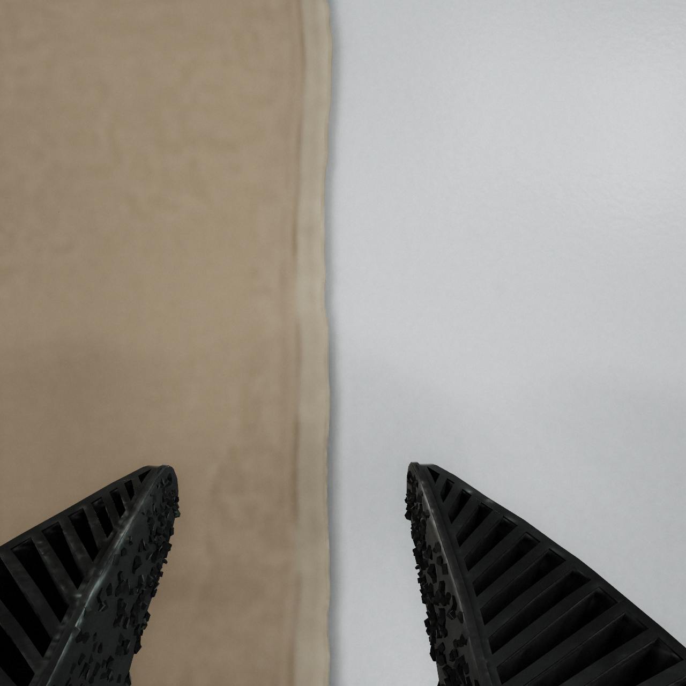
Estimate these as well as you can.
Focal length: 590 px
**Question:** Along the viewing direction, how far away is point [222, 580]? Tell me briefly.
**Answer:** 14.5 cm from the camera.

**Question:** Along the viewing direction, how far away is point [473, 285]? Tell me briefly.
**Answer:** Approximately 16.8 cm.

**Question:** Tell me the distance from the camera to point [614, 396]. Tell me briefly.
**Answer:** 16.0 cm or so.

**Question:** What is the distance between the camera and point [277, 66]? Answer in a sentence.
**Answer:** The camera is 17.9 cm from point [277, 66].

